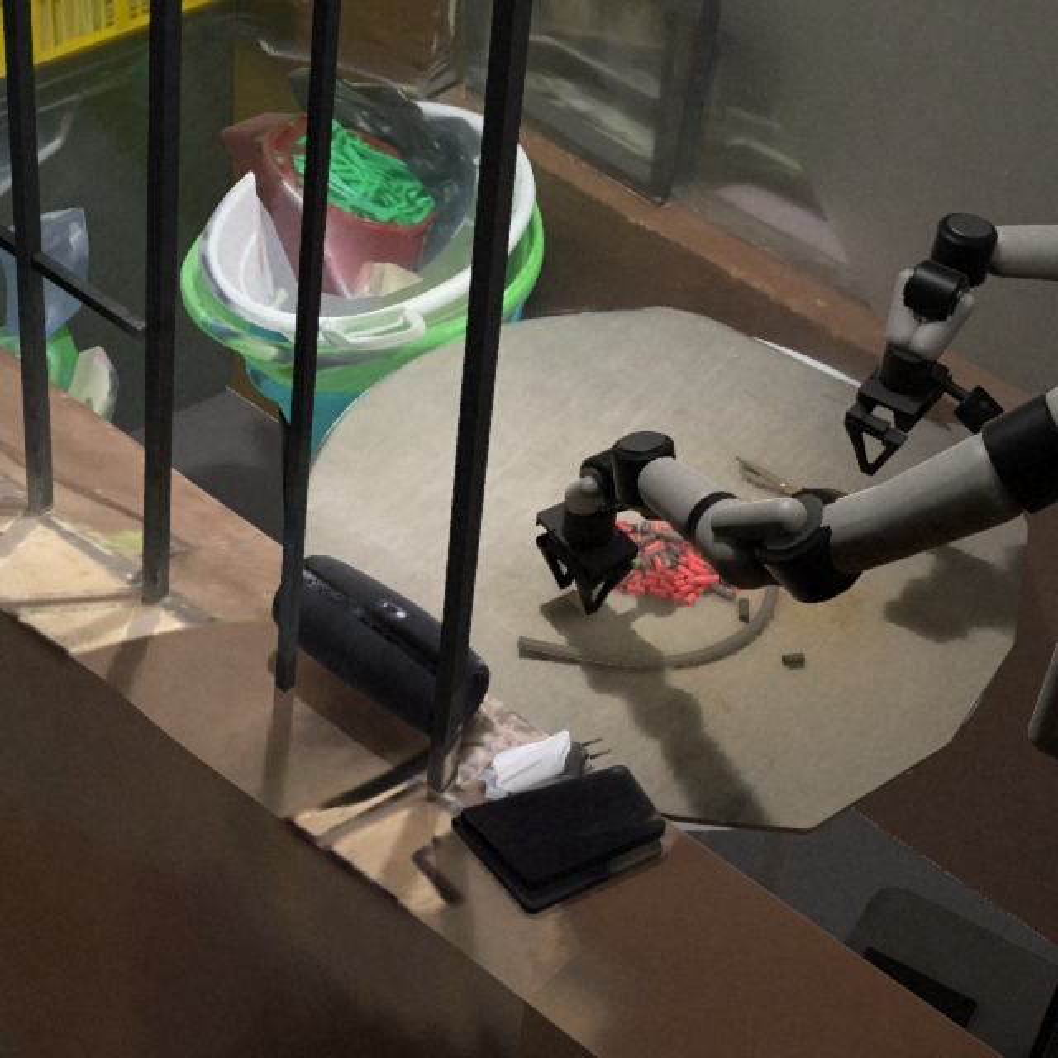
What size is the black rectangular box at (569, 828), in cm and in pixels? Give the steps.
Actual size ≈ 16.2 cm
Edges: (487, 852), (654, 805)
Size in pixels = √((654 − 487)² + (852 − 805)²) = 173 px
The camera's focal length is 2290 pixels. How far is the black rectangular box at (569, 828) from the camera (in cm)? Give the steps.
Depth = focal length × actual size / size in pixels = 2290 × 16.2 / 173 = 214.4 cm
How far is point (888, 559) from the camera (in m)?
1.992
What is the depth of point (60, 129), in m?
3.279
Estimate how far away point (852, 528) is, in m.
1.986
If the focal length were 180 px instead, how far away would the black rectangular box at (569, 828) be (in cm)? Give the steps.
Depth = focal length × actual size / size in pixels = 180 × 16.2 / 173 = 16.9 cm
